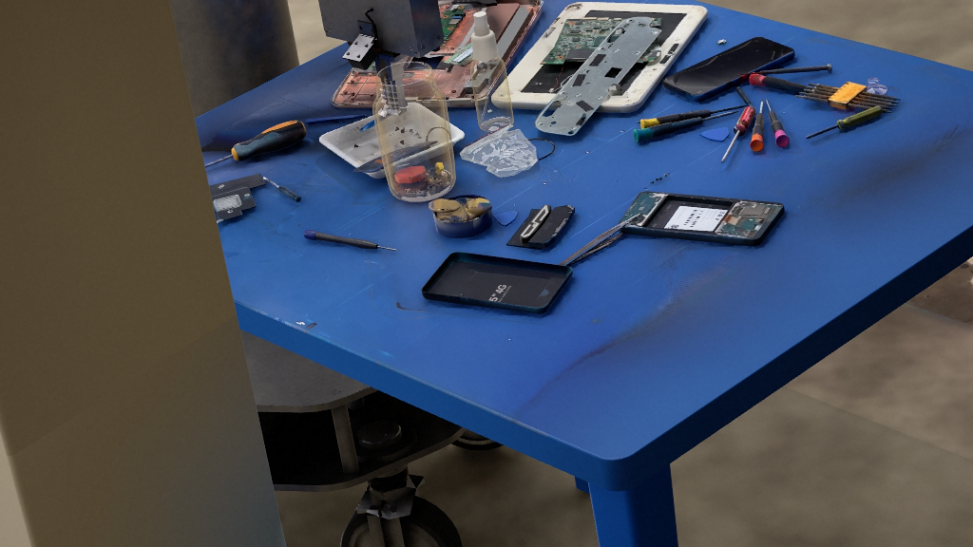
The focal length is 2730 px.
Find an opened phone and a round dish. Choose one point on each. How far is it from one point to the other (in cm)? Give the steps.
Opened phone: pixel (675, 212), depth ≈ 284.9 cm
Round dish: pixel (456, 229), depth ≈ 286.7 cm
Difference across the image ≈ 22.9 cm
Depth difference = 286.7 - 284.9 = 1.8 cm
Distance = √(difference across the image² + depth difference²) = √(22.9² + 1.8²) = 23.0 cm
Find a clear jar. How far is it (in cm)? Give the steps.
Location: (415, 135)
Opposite edges: (402, 62), (425, 201)
Size in the image = √((425 - 402)² + (201 - 62)²) = 141 px
Actual size ≈ 15.1 cm
Depth = focal length · actual size / size in the image = 2730 · 15.1 / 141 = 292.4 cm
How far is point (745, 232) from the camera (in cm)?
277.7
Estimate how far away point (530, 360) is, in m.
2.634
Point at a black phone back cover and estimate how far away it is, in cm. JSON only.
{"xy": [491, 285], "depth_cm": 277.1}
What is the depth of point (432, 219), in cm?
292.0
